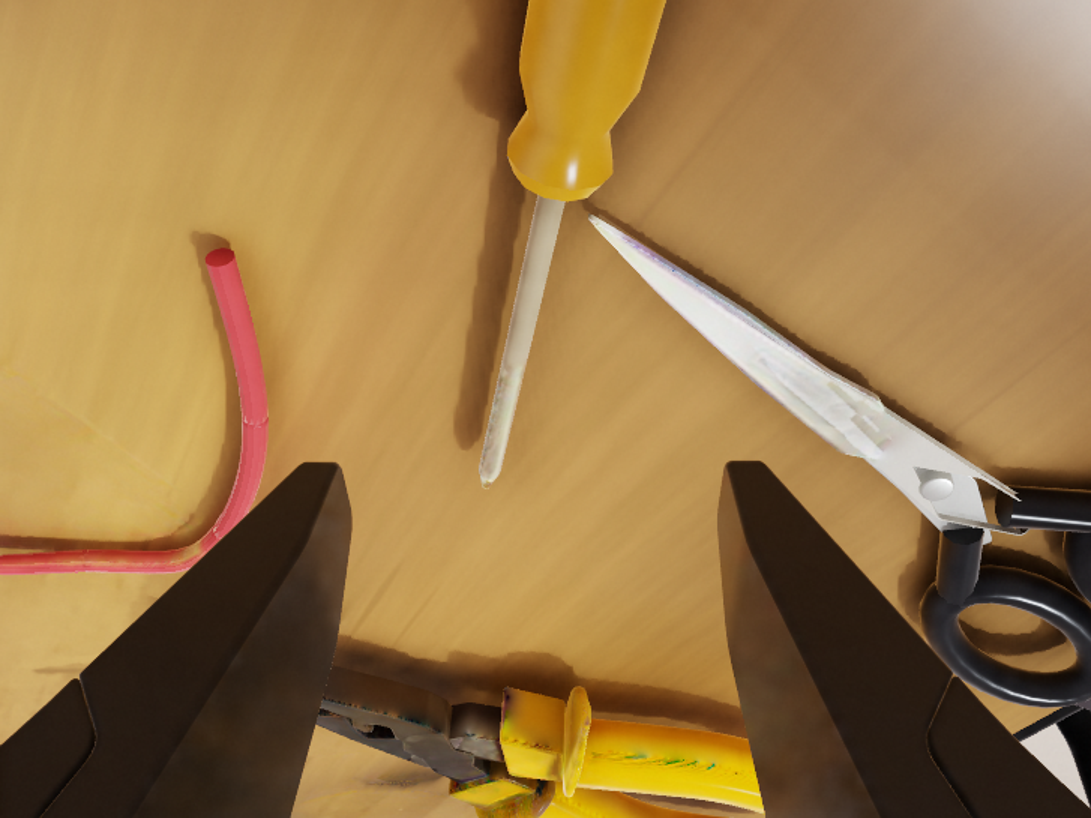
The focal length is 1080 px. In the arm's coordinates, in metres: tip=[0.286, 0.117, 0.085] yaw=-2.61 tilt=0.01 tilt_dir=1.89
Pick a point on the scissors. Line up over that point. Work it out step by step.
Scissors: at (1088, 533)
Spot straight below the gripper: (544, 209)
Error right in the image ≈ 0.103 m
Error up in the image ≈ -0.076 m
Image right, in the arm's axes = (cos(yaw), sin(yaw)) = (cos(-2.61), sin(-2.61)) = (-0.862, -0.507)
Image up, in the arm's axes = (-sin(yaw), cos(yaw)) = (0.507, -0.862)
Move = error right × image right + error up × image up = 0.103 × (-0.862, -0.507) + (-0.076) × (0.507, -0.862) = (-0.127, 0.013) m
New position = tip + move = (0.286, 0.117) + (-0.127, 0.013) = (0.159, 0.130) m
Distance to move = √((-0.127)² + 0.013²) = 0.128 m
Lined up already (within 0.02 m)? 0.128 ≥ 0.02, so no
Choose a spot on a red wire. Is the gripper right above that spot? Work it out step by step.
Red wire: at (255, 410)
Spot straight below the gripper: (544, 209)
Error right in the image ≈ -0.050 m
Error up in the image ≈ -0.045 m
Image right, in the arm's axes = (cos(yaw), sin(yaw)) = (cos(-2.61), sin(-2.61)) = (-0.862, -0.507)
Image up, in the arm's axes = (-sin(yaw), cos(yaw)) = (0.507, -0.862)
Move = error right × image right + error up × image up = -0.050 × (-0.862, -0.507) + (-0.045) × (0.507, -0.862) = (0.020, 0.064) m
New position = tip + move = (0.286, 0.117) + (0.020, 0.064) = (0.306, 0.181) m
Distance to move = √(0.020² + 0.064²) = 0.067 m
Lined up (within 0.02 m)? 0.067 ≥ 0.02, so no
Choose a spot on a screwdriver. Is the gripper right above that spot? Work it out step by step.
Screwdriver: at (595, 84)
Spot straight below the gripper: (544, 209)
Error right in the image ≈ 0.006 m
Error up in the image ≈ 0.023 m
Image right, in the arm's axes = (cos(yaw), sin(yaw)) = (cos(-2.61), sin(-2.61)) = (-0.862, -0.507)
Image up, in the arm's axes = (-sin(yaw), cos(yaw)) = (0.507, -0.862)
Move = error right × image right + error up × image up = 0.006 × (-0.862, -0.507) + 0.023 × (0.507, -0.862) = (0.006, -0.023) m
New position = tip + move = (0.286, 0.117) + (0.006, -0.023) = (0.292, 0.094) m
Distance to move = √(0.006² + (-0.023)²) = 0.024 m
Lined up (within 0.02 m)? 0.024 ≥ 0.02, so no
